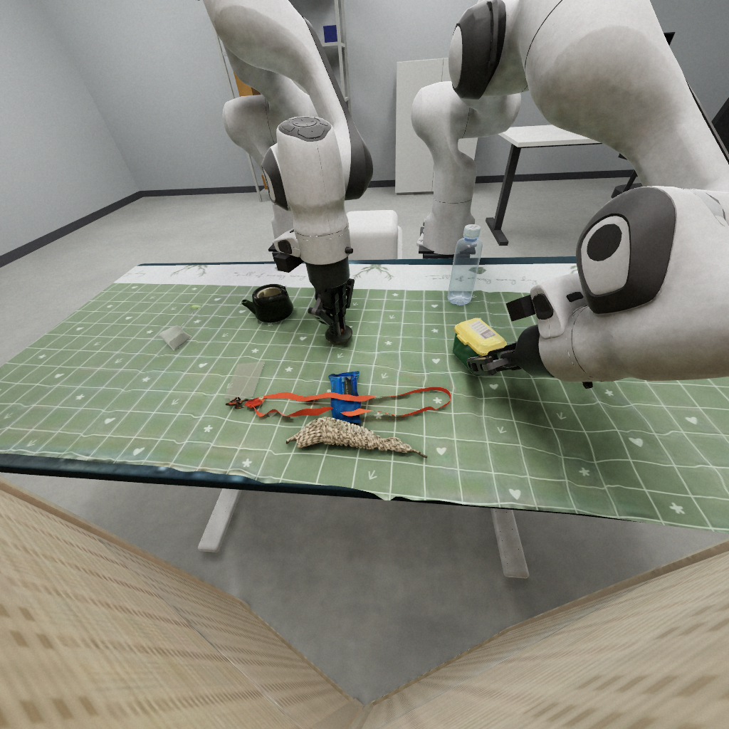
> What's the depth of point x=330, y=203 in this frame?
~16.8 in
> Judging from the image, how far is the clear plastic bottle seen at x=461, y=270 from the orange lanyard seen at x=275, y=396?
~18.5 in
> Depth of the orange lanyard seen at x=275, y=396 from the viewer?
~21.5 in
